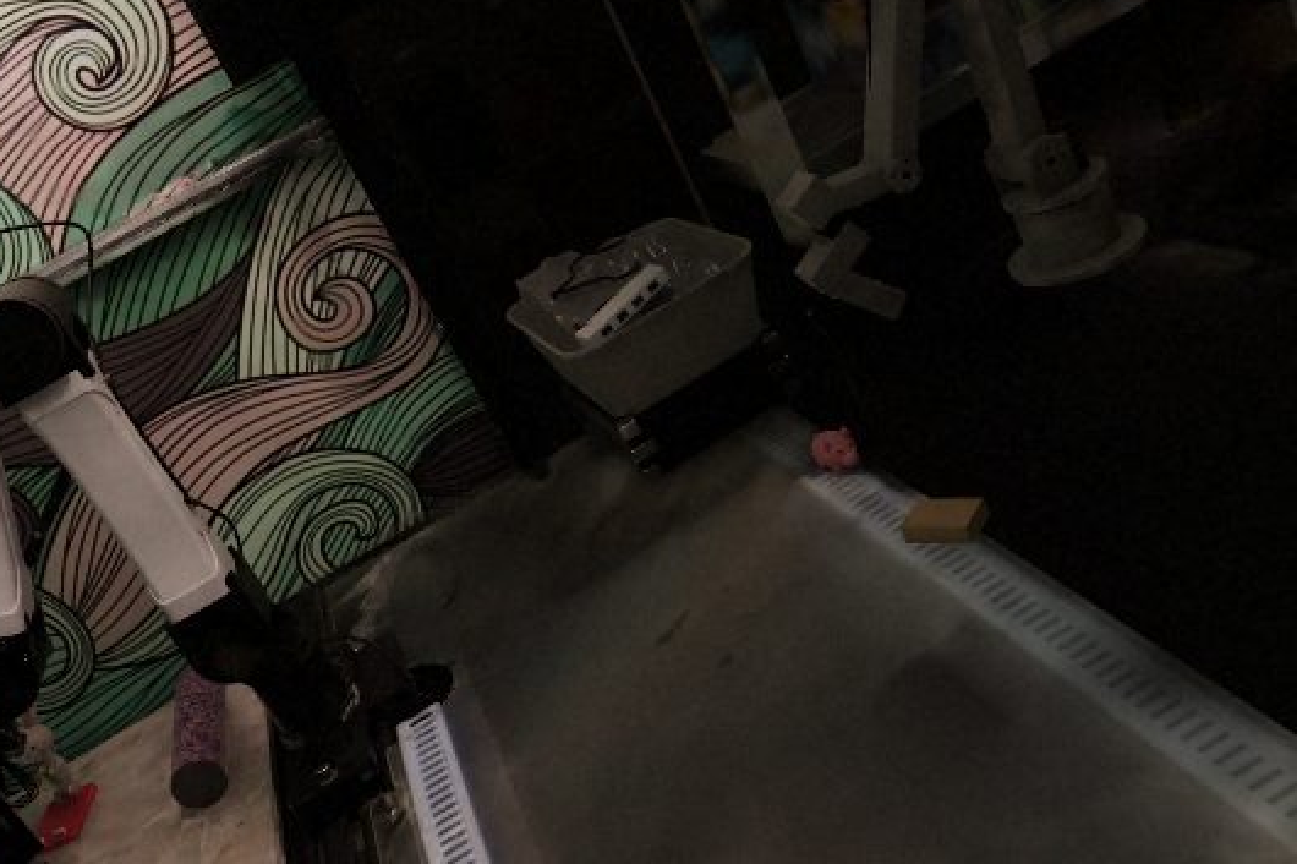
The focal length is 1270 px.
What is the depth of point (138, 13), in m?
1.125
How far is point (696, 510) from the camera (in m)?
1.053
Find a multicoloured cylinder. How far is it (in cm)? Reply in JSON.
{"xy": [204, 742], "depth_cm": 103.4}
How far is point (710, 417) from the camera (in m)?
1.128
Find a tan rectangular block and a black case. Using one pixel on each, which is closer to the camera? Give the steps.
Tan rectangular block: pixel (923, 515), depth ≈ 86.7 cm
Black case: pixel (698, 409), depth ≈ 112.3 cm
Comparison: 86.7 < 112.3
Closer: tan rectangular block
